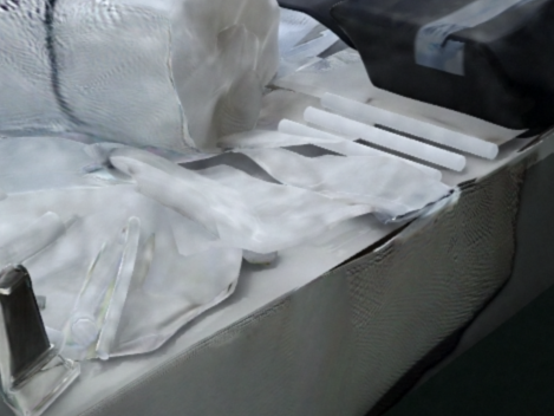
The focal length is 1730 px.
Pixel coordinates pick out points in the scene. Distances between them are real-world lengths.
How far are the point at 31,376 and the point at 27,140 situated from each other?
403mm

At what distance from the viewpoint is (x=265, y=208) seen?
1564 millimetres

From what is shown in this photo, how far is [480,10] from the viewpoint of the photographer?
1.76 m

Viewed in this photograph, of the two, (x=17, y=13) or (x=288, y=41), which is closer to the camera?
(x=17, y=13)

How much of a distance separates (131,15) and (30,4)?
0.11 meters

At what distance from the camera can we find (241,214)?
1531 millimetres

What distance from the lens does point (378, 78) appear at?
1.80 meters

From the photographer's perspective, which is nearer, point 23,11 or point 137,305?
point 137,305

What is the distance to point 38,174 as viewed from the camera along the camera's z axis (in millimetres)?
1614

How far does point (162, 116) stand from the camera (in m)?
1.62

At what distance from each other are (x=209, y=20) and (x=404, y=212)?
28.3 cm

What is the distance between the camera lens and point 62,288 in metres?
1.42

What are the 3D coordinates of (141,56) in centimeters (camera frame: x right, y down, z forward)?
(-12.6, -14.1, 160.7)

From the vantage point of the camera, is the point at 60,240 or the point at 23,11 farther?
the point at 23,11

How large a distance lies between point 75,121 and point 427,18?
37.3 centimetres

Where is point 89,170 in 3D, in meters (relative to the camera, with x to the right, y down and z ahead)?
(-0.176, -0.035, 1.613)

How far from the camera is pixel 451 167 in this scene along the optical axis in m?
1.63
